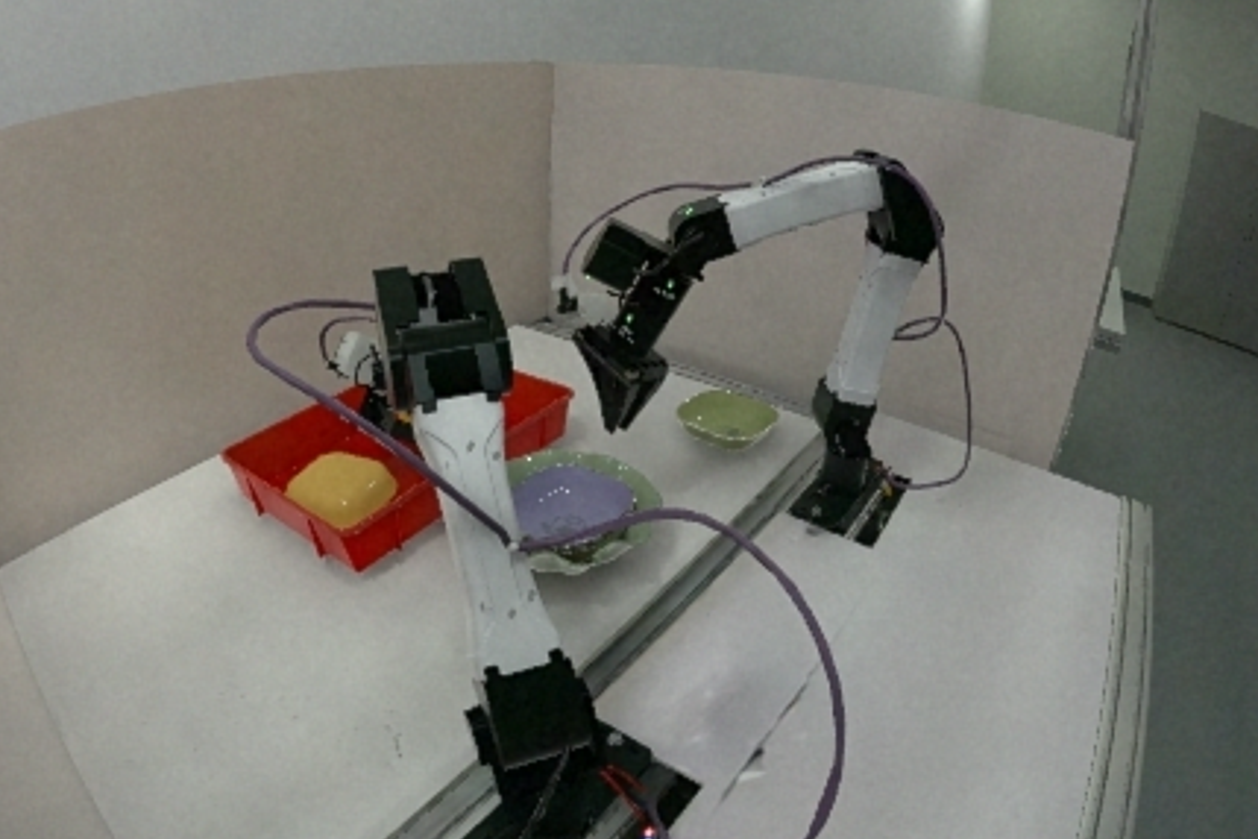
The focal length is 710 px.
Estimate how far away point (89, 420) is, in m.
0.75
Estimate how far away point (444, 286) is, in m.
0.55
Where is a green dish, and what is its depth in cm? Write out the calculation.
Position in the image: (716, 409)
Opposite edges: (680, 404), (768, 433)
Span in pixels = √((768 - 680)² + (433 - 404)²) = 93 px
True span ≈ 14.8 cm
Distance = focal length × true span / span in pixels = 710 × 14.8 / 93 = 113.0 cm
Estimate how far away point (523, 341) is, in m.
1.39
